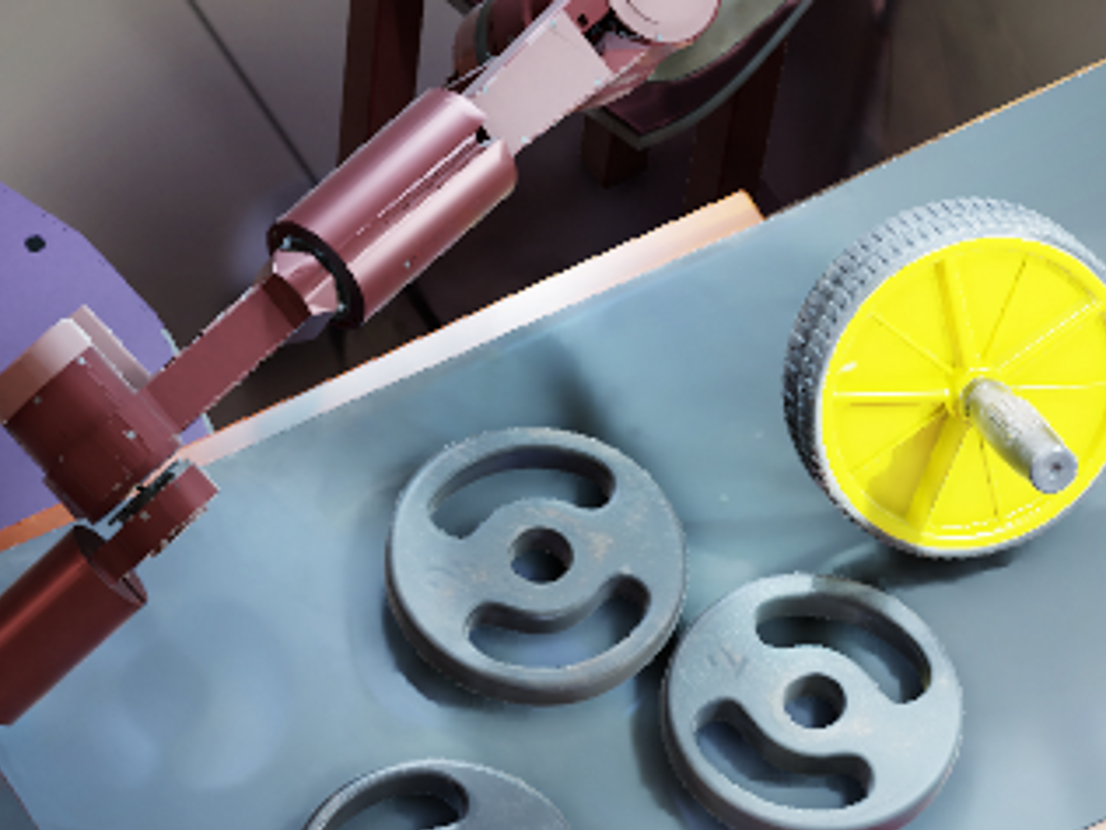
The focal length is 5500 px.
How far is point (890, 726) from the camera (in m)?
2.63
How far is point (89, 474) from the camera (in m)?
2.38
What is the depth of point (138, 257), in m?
3.66
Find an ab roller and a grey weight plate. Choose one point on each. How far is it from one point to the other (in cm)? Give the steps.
Ab roller: at (953, 341), depth ≈ 262.6 cm
Grey weight plate: at (925, 726), depth ≈ 263.1 cm
Difference across the image ≈ 18.4 cm
Depth difference = 263.1 − 262.6 = 0.5 cm
Total distance = √(difference across the image² + depth difference²) = √(18.4² + 0.5²) = 18.4 cm
